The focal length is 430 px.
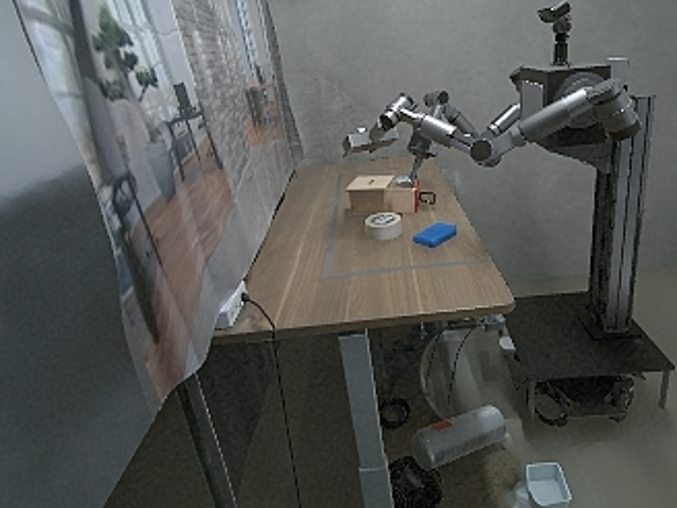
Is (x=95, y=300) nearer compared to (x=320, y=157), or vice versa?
(x=95, y=300)

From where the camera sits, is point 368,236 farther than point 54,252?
No

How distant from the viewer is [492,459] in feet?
5.344

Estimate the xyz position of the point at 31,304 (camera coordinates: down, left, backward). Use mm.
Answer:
(143, 961, -1535)

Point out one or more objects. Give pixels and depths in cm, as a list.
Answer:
- wooden box (370,188): 152.2 cm
- tub (539,486): 150.4 cm

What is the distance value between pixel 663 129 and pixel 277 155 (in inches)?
82.29

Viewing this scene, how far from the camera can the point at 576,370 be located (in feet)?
4.830

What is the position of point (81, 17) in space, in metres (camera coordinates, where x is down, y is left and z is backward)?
(-0.339, 0.360, -0.621)

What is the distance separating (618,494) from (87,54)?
1.846 m

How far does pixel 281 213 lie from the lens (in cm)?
174.8

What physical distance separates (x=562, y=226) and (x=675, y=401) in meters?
1.070

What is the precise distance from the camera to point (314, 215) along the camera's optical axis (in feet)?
5.493

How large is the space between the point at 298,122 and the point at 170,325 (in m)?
1.711

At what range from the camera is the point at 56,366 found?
1.621 meters

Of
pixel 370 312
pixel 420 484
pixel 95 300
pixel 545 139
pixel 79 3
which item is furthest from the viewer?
pixel 95 300

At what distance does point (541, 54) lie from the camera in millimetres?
2013

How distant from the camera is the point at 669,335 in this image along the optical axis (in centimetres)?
198.1

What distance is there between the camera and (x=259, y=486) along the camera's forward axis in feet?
5.694
